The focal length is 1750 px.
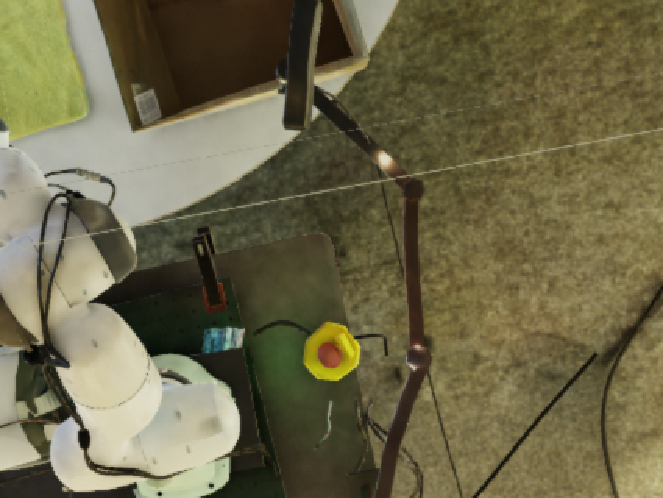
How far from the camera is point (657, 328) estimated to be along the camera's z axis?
3.494m

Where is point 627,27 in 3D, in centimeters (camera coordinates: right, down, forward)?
(58.6, -43.8, 345.3)

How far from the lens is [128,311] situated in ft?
8.848

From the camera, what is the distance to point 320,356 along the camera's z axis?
2.621 m

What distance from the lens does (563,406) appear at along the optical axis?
3502 millimetres

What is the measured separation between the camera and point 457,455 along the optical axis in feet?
11.499

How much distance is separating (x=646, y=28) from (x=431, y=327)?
0.728 m

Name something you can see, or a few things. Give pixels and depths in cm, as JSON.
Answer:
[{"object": "yellow cloth", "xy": [38, 63], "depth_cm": 272.4}, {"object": "stop button", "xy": [343, 352], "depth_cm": 262.4}]

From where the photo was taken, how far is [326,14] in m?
2.720

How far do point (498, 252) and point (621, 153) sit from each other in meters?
0.312

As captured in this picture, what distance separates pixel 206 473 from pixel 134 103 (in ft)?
1.850

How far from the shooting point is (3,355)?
2517 millimetres

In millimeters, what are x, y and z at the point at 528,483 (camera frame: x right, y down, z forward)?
(392, 466, 3511)

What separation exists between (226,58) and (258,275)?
0.343 m

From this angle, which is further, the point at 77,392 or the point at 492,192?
the point at 492,192

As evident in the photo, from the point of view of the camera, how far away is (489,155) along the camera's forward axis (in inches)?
136.43

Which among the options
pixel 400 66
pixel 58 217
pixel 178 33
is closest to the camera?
pixel 58 217

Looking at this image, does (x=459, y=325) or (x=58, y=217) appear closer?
(x=58, y=217)
